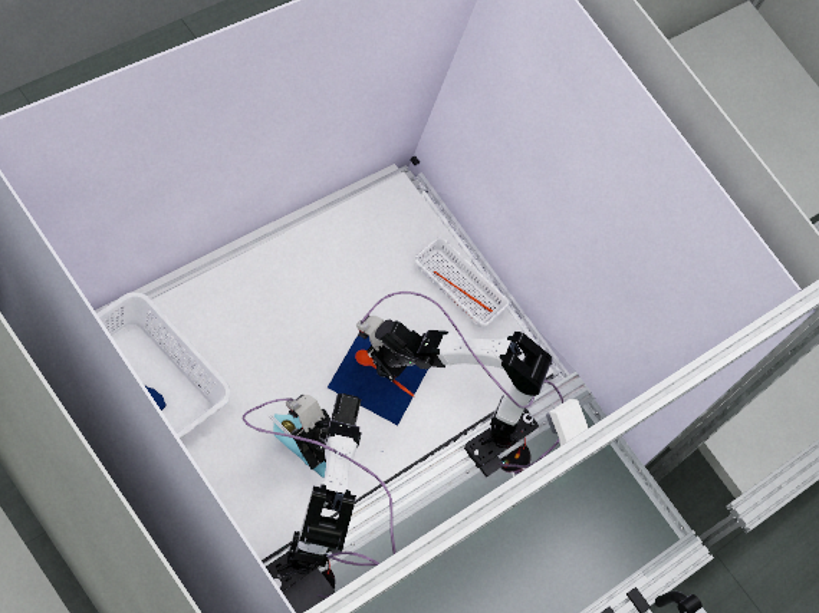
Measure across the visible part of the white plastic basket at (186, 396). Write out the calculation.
Real size ≈ 36.1 cm
Opposite edges: (125, 294), (208, 418)
Size in pixels = √((208 - 125)² + (418 - 294)²) = 149 px
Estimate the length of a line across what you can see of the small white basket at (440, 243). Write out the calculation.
Real size ≈ 26.5 cm
Opposite edges: (425, 248), (497, 317)
Size in pixels = √((497 - 425)² + (317 - 248)²) = 100 px
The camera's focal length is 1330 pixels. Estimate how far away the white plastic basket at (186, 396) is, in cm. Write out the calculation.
Distance from the camera = focal length · real size / size in pixels = 1330 · 36.1 / 149 = 322.2 cm
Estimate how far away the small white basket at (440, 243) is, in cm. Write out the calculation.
Distance from the camera = focal length · real size / size in pixels = 1330 · 26.5 / 100 = 352.4 cm
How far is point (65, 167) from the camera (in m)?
2.581
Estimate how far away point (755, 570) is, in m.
4.326
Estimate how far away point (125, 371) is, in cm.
224.2
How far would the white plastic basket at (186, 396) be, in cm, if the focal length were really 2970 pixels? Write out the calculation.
Distance from the camera = focal length · real size / size in pixels = 2970 · 36.1 / 149 = 719.6 cm
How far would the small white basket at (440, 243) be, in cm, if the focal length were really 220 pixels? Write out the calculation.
Distance from the camera = focal length · real size / size in pixels = 220 · 26.5 / 100 = 58.3 cm
